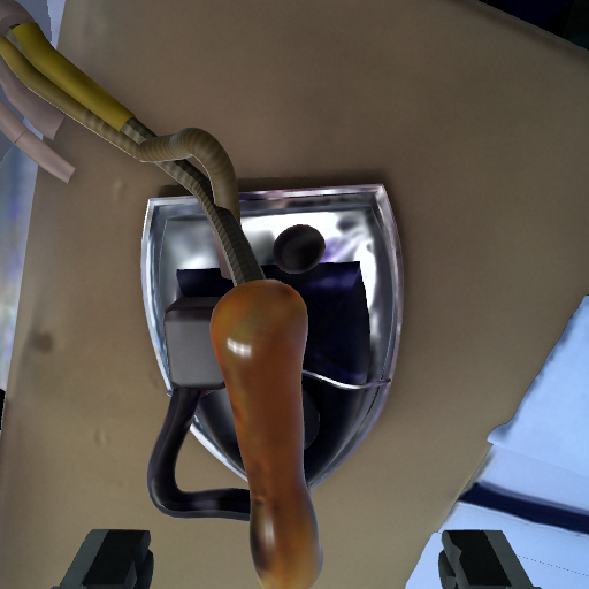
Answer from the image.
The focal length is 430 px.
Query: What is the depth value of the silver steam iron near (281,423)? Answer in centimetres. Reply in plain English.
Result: The z-distance from the camera to the silver steam iron near (281,423) is 15.7 cm.
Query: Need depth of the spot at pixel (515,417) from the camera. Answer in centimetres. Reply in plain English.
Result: Relative to the camera, the spot at pixel (515,417) sits at a depth of 28.7 cm.
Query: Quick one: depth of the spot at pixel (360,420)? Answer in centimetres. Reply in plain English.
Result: The estimated depth of the spot at pixel (360,420) from the camera is 26.5 cm.
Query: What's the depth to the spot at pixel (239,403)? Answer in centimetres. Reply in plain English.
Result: The depth of the spot at pixel (239,403) is 15.0 cm.
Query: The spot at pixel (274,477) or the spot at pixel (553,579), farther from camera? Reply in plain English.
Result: As for the spot at pixel (274,477) and the spot at pixel (553,579), the farther away is the spot at pixel (553,579).
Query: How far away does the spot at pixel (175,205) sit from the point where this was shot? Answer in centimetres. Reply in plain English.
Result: The camera is separated from the spot at pixel (175,205) by 23.3 cm.
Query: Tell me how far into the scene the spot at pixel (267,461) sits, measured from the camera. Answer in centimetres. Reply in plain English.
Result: As far as I can tell, the spot at pixel (267,461) is 16.4 cm from the camera.
